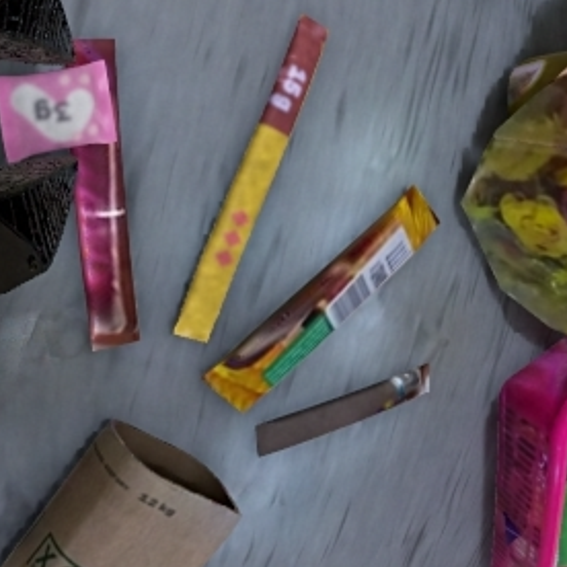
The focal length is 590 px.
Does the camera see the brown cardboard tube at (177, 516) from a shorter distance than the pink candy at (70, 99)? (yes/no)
No.
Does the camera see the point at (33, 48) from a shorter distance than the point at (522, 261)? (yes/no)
Yes.
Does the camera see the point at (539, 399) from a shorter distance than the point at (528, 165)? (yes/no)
No.
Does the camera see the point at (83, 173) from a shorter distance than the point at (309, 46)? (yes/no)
Yes.
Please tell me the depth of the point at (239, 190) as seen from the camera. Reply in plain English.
I'd say 0.271 m.
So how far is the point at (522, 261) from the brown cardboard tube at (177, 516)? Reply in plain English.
0.246 m
